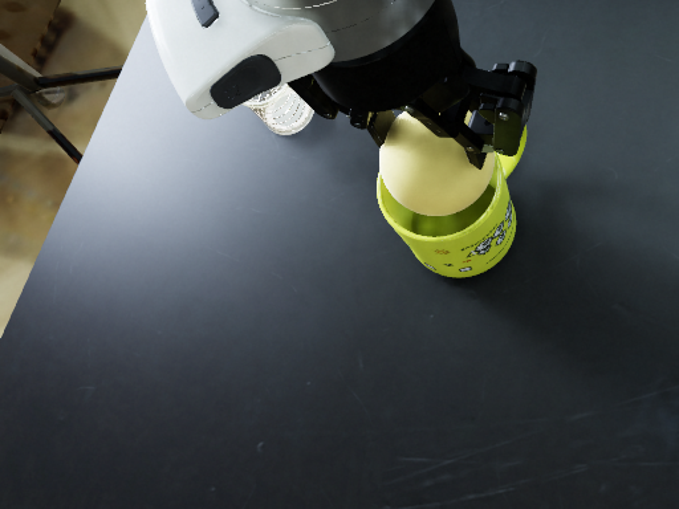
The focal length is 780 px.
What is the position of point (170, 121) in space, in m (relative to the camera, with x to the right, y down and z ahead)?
(-0.159, -0.125, 0.735)

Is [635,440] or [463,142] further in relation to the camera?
[635,440]

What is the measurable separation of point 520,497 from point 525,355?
9.9 centimetres

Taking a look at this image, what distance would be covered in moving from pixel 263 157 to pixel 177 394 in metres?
0.217

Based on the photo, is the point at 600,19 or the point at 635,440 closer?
the point at 635,440

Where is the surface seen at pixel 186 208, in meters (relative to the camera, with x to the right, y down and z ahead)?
(-0.137, -0.041, 0.700)

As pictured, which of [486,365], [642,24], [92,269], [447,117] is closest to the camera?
[447,117]

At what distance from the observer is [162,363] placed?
26.05 inches

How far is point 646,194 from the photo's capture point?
57.7cm

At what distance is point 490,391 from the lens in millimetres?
571

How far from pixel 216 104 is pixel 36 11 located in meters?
1.773

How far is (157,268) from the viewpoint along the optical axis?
2.268 ft

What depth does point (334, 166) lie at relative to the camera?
666mm

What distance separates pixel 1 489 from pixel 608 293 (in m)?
0.527

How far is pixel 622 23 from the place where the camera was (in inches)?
24.51

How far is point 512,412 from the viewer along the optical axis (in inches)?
22.10

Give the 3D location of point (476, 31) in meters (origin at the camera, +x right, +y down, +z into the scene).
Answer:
(0.116, -0.189, 0.661)

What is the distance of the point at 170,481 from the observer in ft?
2.060

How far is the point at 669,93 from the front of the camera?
59.4cm

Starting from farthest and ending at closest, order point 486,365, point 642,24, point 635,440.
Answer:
point 642,24 > point 486,365 > point 635,440

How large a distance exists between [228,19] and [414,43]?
7.9 centimetres

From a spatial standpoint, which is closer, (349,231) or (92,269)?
(349,231)
